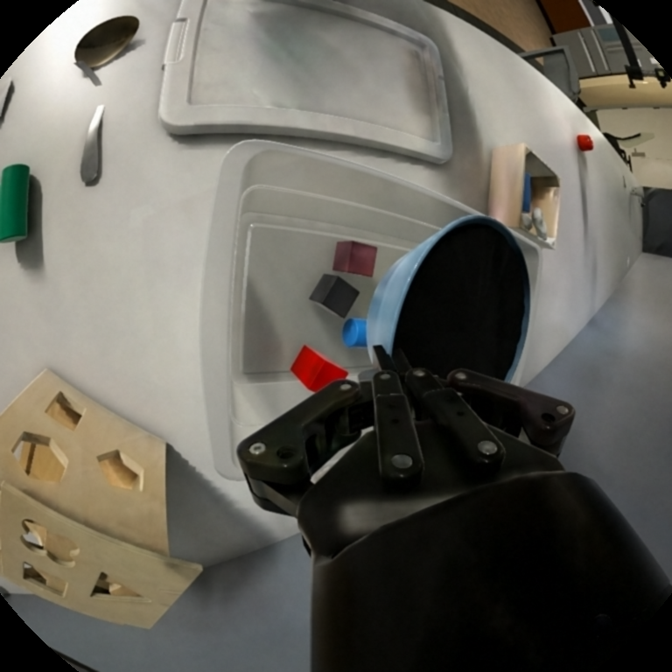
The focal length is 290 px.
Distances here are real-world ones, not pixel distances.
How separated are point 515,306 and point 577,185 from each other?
2.361 feet

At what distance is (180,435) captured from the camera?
9.73 inches

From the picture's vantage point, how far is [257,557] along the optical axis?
31.6cm

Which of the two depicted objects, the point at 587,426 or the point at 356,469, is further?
the point at 587,426

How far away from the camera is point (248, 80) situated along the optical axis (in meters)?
0.182

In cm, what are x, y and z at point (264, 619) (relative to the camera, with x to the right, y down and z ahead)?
(-8.6, 34.2, 22.6)

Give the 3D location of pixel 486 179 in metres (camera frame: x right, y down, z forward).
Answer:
(0.226, -0.234, 0.353)

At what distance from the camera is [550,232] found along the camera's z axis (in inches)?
14.79

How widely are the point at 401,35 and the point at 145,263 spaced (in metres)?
0.402

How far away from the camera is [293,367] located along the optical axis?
0.275 metres

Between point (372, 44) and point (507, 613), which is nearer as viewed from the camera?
point (507, 613)

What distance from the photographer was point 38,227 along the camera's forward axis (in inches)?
5.50

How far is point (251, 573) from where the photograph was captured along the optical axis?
0.291m

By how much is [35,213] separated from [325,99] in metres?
0.287

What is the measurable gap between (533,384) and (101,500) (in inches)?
29.47

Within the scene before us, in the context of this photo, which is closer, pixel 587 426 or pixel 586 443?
pixel 586 443

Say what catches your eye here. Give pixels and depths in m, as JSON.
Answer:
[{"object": "dark block", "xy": [335, 297], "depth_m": 0.251}, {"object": "dull red block", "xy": [361, 254], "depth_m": 0.252}, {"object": "wooden toy", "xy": [155, 586], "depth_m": 0.115}]

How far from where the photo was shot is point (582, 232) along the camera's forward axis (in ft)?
1.953
